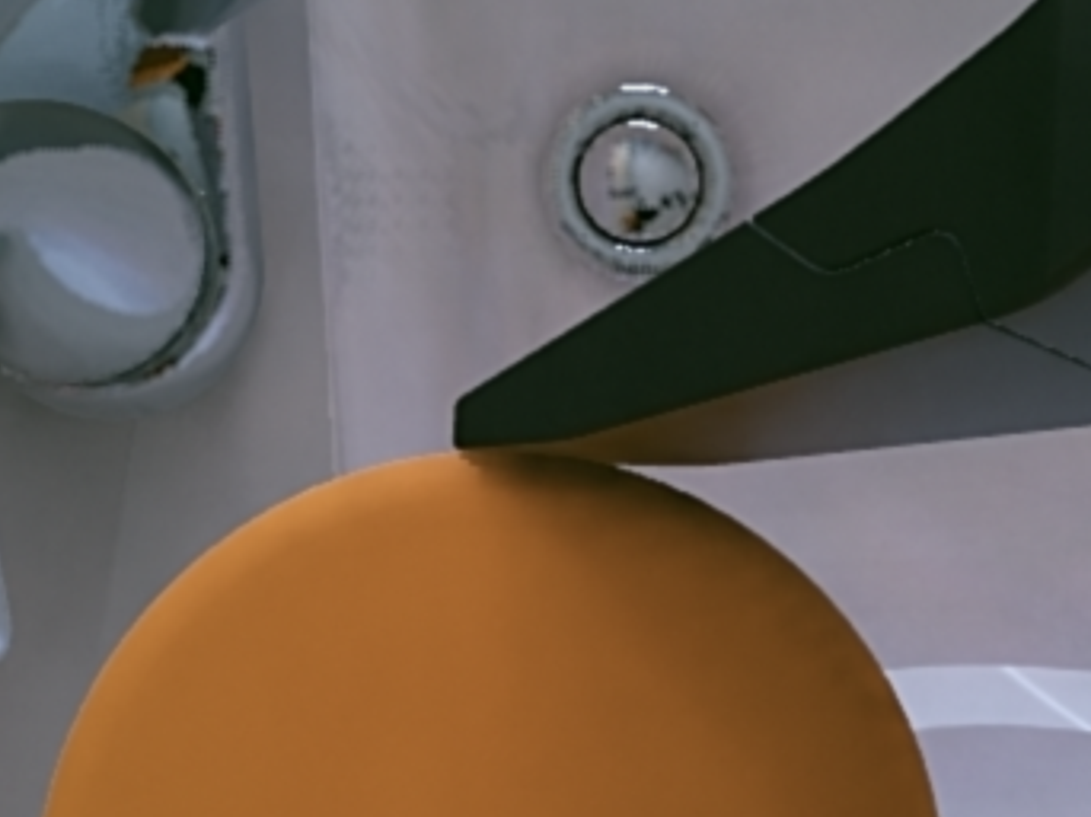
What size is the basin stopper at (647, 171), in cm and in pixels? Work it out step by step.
Real span ≈ 3.2 cm
Edge pixels: (596, 223), (679, 140)
Apparent span = √((679 - 596)² + (223 - 140)²) = 117 px
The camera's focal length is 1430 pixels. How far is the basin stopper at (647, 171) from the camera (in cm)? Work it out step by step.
Distance from the camera = focal length × real span / apparent span = 1430 × 3.2 / 117 = 39.1 cm
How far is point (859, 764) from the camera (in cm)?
11.3
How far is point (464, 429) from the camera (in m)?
0.112
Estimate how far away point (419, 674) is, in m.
0.111
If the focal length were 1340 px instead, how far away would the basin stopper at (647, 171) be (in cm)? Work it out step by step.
Distance from the camera = focal length × real span / apparent span = 1340 × 3.2 / 117 = 36.6 cm
